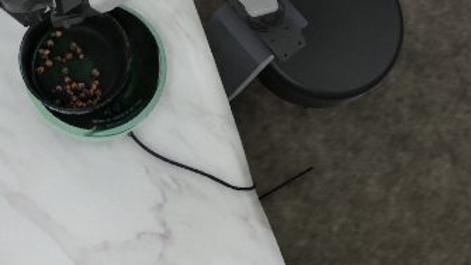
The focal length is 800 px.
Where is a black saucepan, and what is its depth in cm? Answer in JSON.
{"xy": [96, 33], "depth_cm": 147.9}
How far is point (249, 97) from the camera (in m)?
2.341
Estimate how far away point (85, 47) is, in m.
1.470
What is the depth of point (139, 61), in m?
1.485
